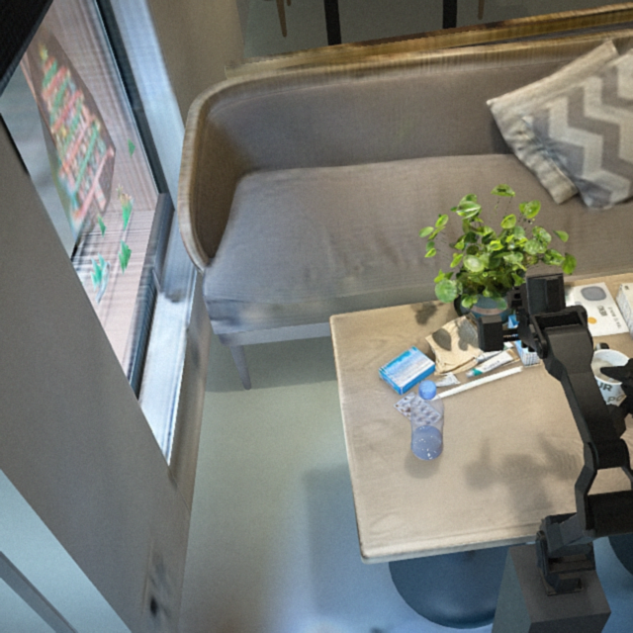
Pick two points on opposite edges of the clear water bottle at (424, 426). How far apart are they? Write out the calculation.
Actual size ≈ 6.1 cm
Endpoints: (411, 426), (442, 426)
Size in the image = 442 - 411 = 31 px
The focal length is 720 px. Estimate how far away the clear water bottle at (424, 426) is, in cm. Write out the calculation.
Distance = focal length * actual size / size in the image = 720 * 6.1 / 31 = 141.7 cm
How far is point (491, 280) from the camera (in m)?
1.658
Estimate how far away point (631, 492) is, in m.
0.974
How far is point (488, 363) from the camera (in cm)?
162.0
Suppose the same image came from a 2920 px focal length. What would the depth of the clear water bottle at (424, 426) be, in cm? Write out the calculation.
Distance = focal length * actual size / size in the image = 2920 * 6.1 / 31 = 574.6 cm
